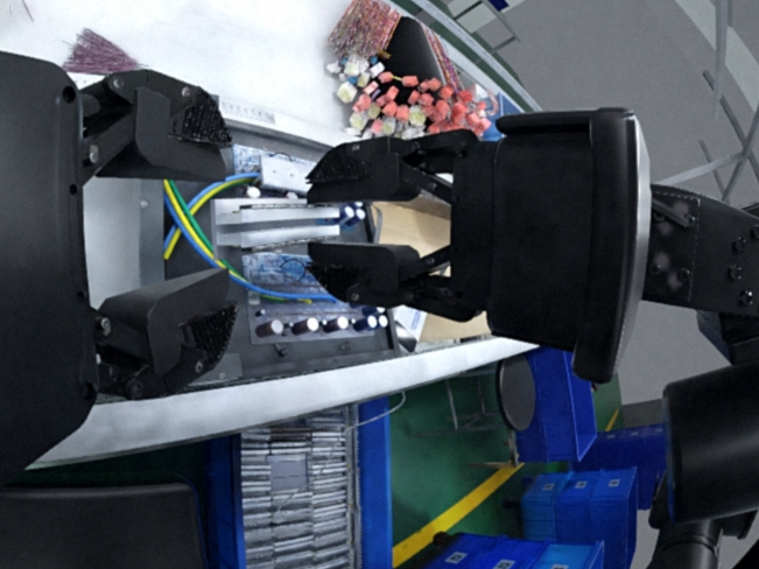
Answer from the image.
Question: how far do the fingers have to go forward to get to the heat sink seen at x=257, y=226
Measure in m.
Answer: 0.060

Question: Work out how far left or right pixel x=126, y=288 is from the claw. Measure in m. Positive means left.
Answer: +0.212

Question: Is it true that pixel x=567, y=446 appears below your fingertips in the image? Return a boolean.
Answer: true

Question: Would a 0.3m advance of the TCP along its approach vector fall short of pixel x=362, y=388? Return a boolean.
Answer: false

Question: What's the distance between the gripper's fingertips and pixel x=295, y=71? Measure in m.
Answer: 0.446

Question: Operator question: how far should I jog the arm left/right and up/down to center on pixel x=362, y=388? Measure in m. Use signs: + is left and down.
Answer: -0.053, +0.186

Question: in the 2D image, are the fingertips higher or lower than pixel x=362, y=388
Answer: higher

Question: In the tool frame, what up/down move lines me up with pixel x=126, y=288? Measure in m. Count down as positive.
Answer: +0.063

